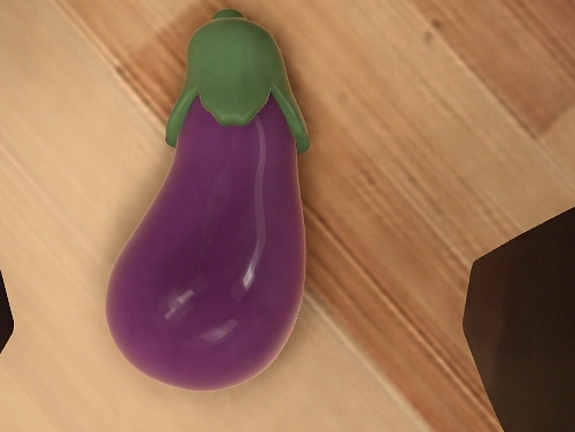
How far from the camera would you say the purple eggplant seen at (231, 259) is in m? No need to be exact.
0.12
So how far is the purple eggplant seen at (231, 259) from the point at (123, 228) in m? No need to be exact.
0.03
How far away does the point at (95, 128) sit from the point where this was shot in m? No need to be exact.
0.14
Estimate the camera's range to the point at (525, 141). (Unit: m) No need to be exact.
0.15
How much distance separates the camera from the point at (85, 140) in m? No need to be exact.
0.14
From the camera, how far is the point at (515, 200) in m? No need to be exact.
0.14
